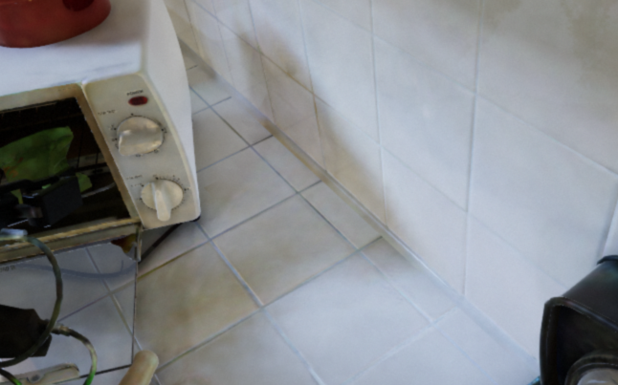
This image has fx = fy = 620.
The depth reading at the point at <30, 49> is 23 inches.
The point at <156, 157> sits 23 inches from the camera.
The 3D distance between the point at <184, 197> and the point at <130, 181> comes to 2 inches.
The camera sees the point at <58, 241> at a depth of 25 inches.
